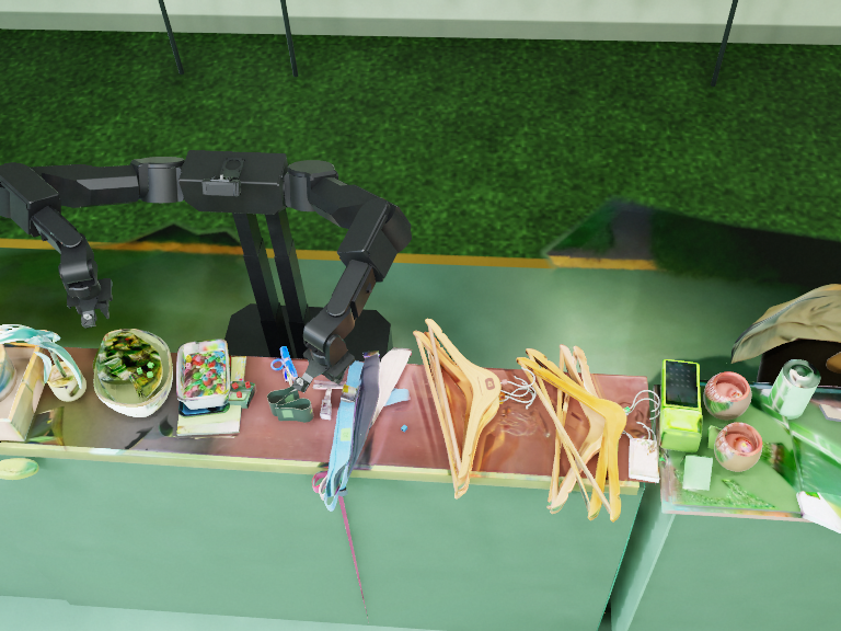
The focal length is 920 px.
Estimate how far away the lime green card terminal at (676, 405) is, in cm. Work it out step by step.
Actual span ≈ 9.0 cm
Edges: (660, 405), (700, 405)
Span in the image = 700 - 660 = 40 px
Depth = focal length * actual span / span in the image = 920 * 9.0 / 40 = 207.0 cm
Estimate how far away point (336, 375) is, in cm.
200.0
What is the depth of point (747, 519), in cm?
206.8
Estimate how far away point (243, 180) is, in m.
2.330
